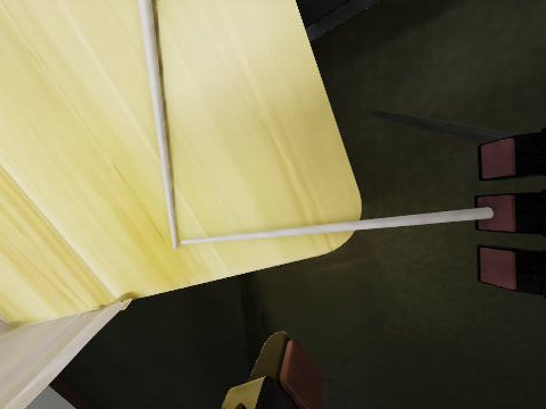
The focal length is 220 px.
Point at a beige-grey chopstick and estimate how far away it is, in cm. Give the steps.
Position in the image: (395, 222)
Edge pixels: (182, 243), (493, 212)
Span in pixels = √((493 - 182)² + (243 - 212)²) = 313 px
Actual span ≈ 24.7 cm
Depth = focal length × actual span / span in pixels = 220 × 24.7 / 313 = 17.4 cm
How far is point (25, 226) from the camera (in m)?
0.270
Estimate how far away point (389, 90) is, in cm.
75.3
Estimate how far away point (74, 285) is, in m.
0.302
